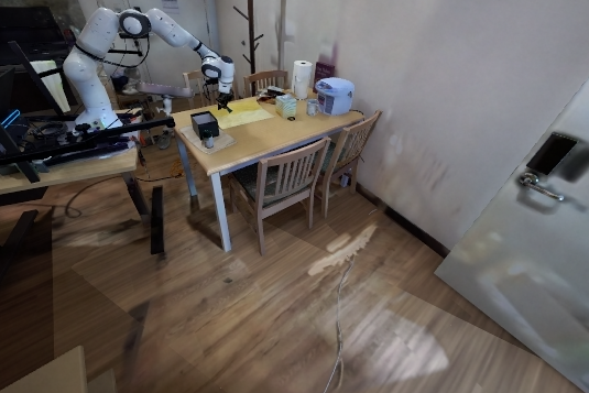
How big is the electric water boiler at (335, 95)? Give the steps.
Actual size ≈ 27.7 cm
Edge pixels: (335, 78), (335, 115)
Size in pixels = 115 - 78 = 37 px
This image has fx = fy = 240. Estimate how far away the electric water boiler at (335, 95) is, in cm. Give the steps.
Distance = focal length × actual size / size in pixels = 240 × 27.7 / 37 = 179.7 cm
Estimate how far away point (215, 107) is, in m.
1.86
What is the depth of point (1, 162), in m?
0.68
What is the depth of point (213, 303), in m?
1.49
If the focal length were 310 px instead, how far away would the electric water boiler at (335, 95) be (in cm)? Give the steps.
Distance = focal length × actual size / size in pixels = 310 × 27.7 / 37 = 232.1 cm
